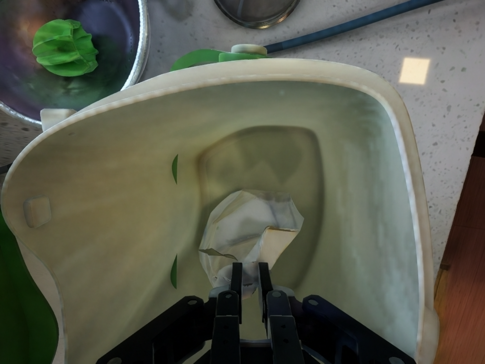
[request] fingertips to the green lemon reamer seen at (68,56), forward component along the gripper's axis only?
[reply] about 12.9 cm
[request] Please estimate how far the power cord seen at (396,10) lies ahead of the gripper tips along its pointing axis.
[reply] about 10.7 cm
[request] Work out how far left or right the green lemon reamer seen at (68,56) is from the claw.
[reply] left: 18.1 cm
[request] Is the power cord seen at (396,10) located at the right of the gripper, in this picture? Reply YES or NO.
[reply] YES
